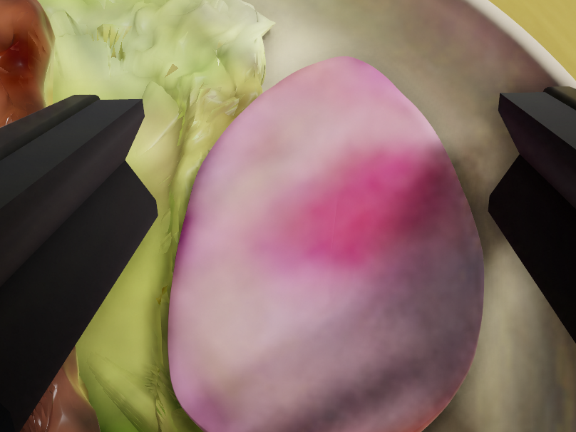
(1) Is the pink food slice at 297,339 less than 7 cm away from where the picture was taken? Return JSON.
Solution: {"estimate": false}
(2) Which has the larger distance to the camera, the spot at 567,177 or the spot at 260,248? Return JSON.
Solution: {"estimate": "spot at 260,248"}
(3) Determine whether the spot at 129,420 is positioned at a distance of less than 13 cm from the camera. Return JSON.
Solution: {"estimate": true}
(4) Need to know the nearer one: the spot at 399,77 or the spot at 463,282. Return JSON.
Solution: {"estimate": "spot at 463,282"}
(5) Compute the depth of the spot at 294,140 in camera coordinates. (in cm) Return JSON.
Solution: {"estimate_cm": 11.4}
